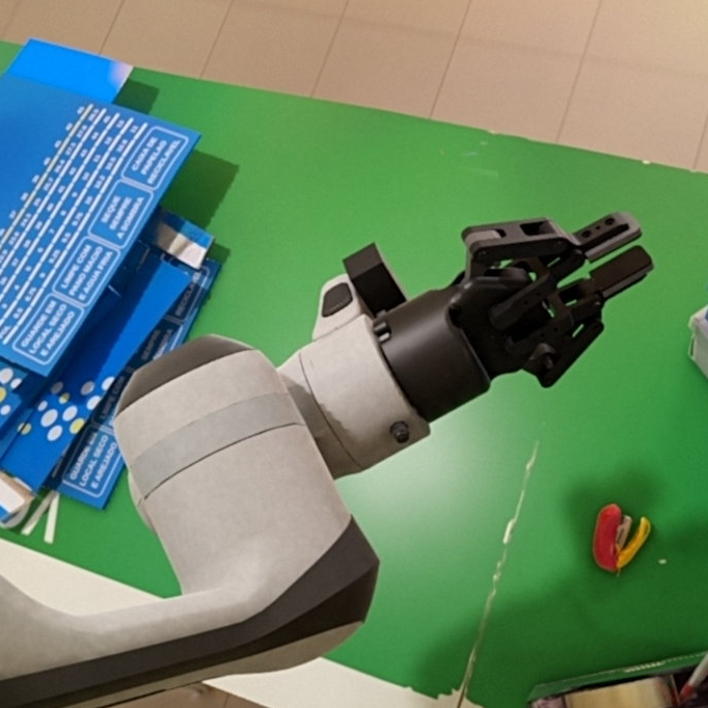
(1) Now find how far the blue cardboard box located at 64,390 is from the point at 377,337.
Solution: Looks like 58.6 centimetres.
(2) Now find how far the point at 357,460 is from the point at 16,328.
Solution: Looks like 57.4 centimetres.
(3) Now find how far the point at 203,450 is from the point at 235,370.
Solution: Looks like 4.6 centimetres.
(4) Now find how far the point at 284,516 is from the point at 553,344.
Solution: Looks like 23.6 centimetres.
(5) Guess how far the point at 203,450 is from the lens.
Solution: I'd estimate 50.2 centimetres.
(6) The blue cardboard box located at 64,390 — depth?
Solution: I'd estimate 109.1 centimetres.
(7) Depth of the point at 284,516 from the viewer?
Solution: About 49.6 centimetres from the camera.
